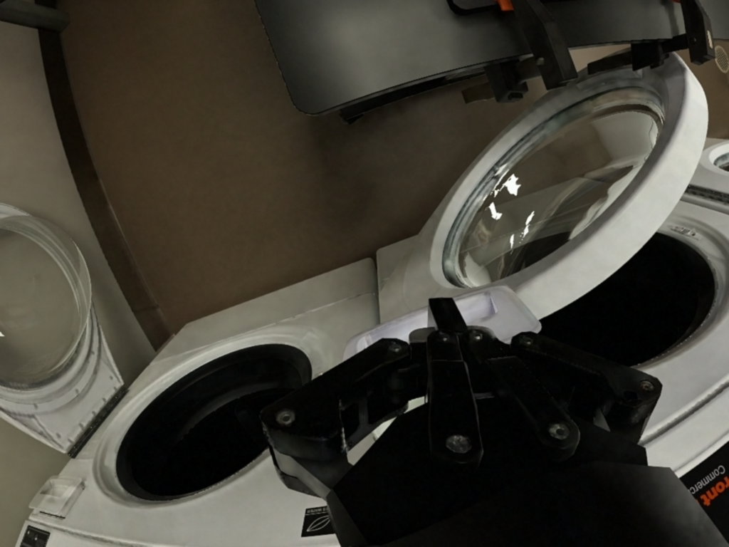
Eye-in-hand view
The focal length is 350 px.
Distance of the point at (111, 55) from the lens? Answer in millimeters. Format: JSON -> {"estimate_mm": 852}
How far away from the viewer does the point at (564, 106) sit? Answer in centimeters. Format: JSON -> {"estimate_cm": 49.5}
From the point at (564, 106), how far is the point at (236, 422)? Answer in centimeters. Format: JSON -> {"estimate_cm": 108.8}
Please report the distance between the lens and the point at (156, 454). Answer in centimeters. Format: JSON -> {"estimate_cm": 63.7}
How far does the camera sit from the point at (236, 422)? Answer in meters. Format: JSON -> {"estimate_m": 0.907}
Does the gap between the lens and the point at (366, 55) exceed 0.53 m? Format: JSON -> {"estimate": false}
